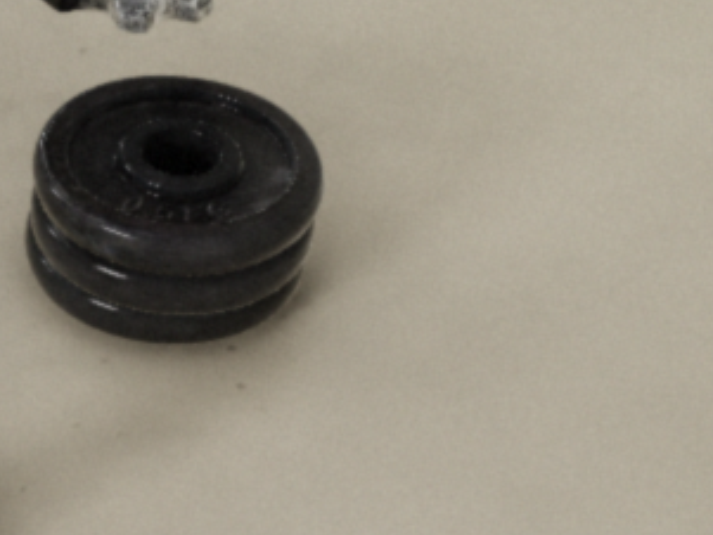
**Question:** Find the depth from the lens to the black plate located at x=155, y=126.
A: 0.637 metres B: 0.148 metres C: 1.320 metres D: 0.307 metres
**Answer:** A: 0.637 metres

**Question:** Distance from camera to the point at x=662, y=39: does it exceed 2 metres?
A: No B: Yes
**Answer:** A: No

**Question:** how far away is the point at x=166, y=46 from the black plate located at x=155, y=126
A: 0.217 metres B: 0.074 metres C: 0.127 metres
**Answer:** C: 0.127 metres

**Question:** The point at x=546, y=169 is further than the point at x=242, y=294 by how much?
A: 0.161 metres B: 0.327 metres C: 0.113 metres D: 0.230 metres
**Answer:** C: 0.113 metres

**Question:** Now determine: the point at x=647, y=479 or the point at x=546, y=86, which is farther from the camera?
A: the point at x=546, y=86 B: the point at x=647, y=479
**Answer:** A: the point at x=546, y=86

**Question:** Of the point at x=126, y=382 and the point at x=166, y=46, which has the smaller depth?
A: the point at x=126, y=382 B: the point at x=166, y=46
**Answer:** A: the point at x=126, y=382

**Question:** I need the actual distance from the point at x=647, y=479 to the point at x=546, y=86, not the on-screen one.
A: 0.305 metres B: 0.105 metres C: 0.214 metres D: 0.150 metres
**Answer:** C: 0.214 metres

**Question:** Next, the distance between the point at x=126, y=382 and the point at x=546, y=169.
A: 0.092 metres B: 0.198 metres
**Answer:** B: 0.198 metres

